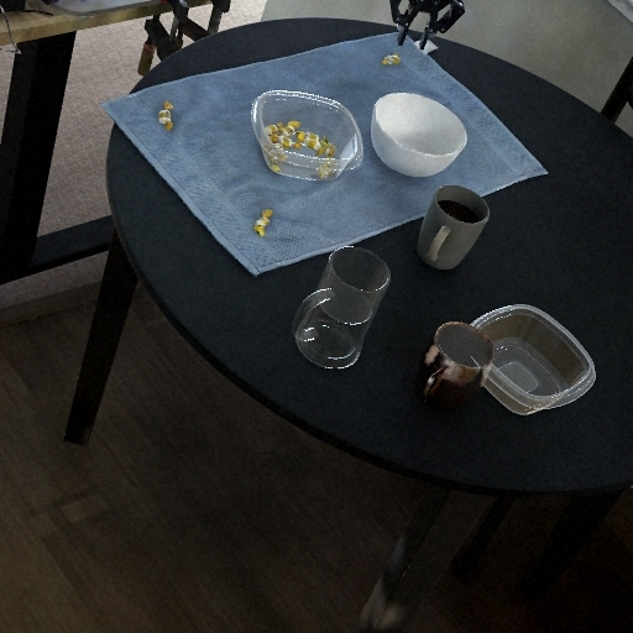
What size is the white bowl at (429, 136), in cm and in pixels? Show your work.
Actual size ≈ 15.1 cm
Edge pixels: (372, 114), (457, 156)
Size in pixels = √((457 - 372)² + (156 - 114)²) = 95 px
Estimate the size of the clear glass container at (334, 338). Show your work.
Actual size ≈ 17.2 cm
Edge pixels: (315, 364), (363, 248)
Size in pixels = √((363 - 315)² + (364 - 248)²) = 126 px
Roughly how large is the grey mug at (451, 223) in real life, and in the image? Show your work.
Actual size ≈ 12.9 cm
Edge pixels: (431, 265), (469, 189)
Size in pixels = √((469 - 431)² + (265 - 189)²) = 85 px
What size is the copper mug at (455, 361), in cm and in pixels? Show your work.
Actual size ≈ 12.3 cm
Edge pixels: (433, 406), (474, 326)
Size in pixels = √((474 - 433)² + (406 - 326)²) = 90 px
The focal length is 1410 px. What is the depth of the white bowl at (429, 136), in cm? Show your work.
Depth = focal length × actual size / size in pixels = 1410 × 15.1 / 95 = 224.1 cm
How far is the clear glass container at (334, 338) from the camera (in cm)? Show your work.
Depth = focal length × actual size / size in pixels = 1410 × 17.2 / 126 = 192.5 cm
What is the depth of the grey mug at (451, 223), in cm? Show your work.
Depth = focal length × actual size / size in pixels = 1410 × 12.9 / 85 = 214.0 cm
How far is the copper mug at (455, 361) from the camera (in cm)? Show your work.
Depth = focal length × actual size / size in pixels = 1410 × 12.3 / 90 = 192.7 cm
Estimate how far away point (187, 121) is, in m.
2.20
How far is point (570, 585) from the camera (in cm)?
277.4
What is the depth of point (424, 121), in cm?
233.8
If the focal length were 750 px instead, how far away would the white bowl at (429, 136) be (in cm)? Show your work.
Depth = focal length × actual size / size in pixels = 750 × 15.1 / 95 = 119.2 cm
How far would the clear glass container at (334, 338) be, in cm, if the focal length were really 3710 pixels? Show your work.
Depth = focal length × actual size / size in pixels = 3710 × 17.2 / 126 = 506.4 cm
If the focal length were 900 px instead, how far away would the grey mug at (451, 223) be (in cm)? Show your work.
Depth = focal length × actual size / size in pixels = 900 × 12.9 / 85 = 136.6 cm
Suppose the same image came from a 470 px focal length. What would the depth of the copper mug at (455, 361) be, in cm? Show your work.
Depth = focal length × actual size / size in pixels = 470 × 12.3 / 90 = 64.2 cm
